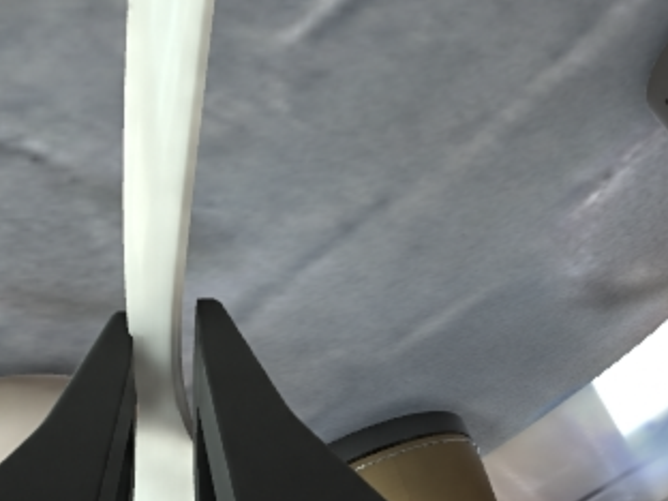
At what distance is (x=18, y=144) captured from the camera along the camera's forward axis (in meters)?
0.253

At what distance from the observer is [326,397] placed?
0.489 m

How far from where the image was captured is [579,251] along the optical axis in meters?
0.470

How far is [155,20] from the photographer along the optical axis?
8.8 cm

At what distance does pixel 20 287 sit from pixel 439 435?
0.334m

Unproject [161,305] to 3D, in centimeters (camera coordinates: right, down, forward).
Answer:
(-2.1, 0.7, 10.0)

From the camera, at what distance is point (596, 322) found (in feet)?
1.869

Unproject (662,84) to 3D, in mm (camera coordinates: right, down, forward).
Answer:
(147, -69, 352)

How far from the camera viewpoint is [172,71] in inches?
3.50

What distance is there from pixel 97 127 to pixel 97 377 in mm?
184

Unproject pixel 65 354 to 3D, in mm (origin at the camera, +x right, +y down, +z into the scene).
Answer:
(-116, 47, 356)

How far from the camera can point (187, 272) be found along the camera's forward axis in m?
0.341

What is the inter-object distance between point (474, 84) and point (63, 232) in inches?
6.45

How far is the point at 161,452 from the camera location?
0.412 ft

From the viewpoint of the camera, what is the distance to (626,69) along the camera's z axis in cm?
35.2
